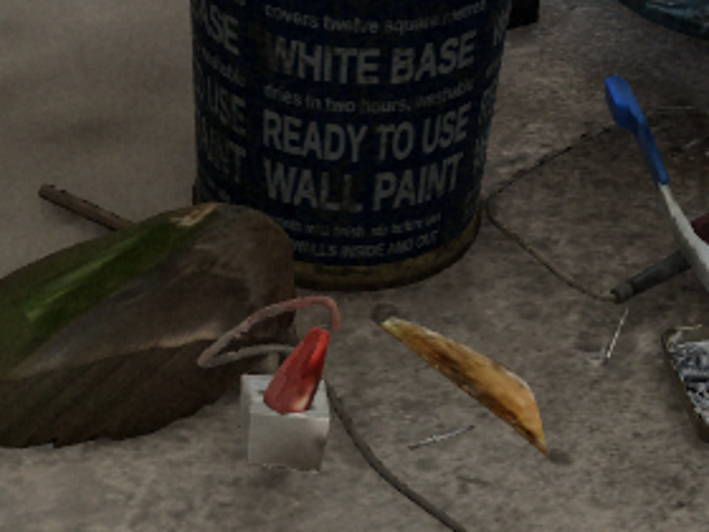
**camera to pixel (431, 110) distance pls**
1.52 m

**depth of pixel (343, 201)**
1.55 m

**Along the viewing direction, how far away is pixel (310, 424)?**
1.37 m

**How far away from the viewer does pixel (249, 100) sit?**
1.52 m

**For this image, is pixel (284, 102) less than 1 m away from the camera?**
no

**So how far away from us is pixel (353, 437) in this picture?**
1.45 m

